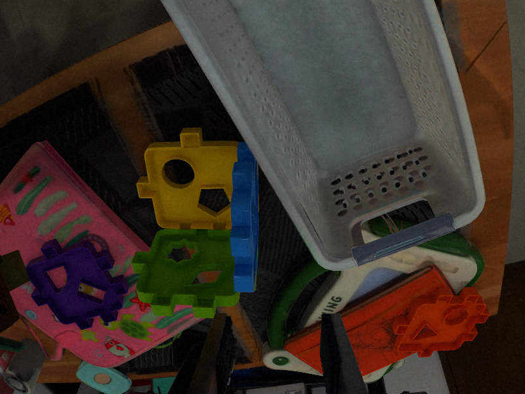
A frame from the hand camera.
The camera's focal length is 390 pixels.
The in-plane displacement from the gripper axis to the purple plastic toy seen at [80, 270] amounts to 224 millimetres left and 59 millimetres down.
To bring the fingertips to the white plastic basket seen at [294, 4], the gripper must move 14 millimetres right, 197 millimetres up and 152 millimetres forward.
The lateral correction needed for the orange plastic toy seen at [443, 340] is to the right.
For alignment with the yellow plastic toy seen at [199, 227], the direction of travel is left.
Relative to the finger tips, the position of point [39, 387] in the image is lower.
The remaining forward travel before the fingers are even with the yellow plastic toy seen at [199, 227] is 217 millimetres.
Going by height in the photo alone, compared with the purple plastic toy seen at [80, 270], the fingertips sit lower.
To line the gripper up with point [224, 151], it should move 50 millimetres left and 70 millimetres up.
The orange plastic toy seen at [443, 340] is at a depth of 471 millimetres.
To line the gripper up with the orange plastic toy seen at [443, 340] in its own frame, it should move 222 millimetres right and 175 millimetres down.
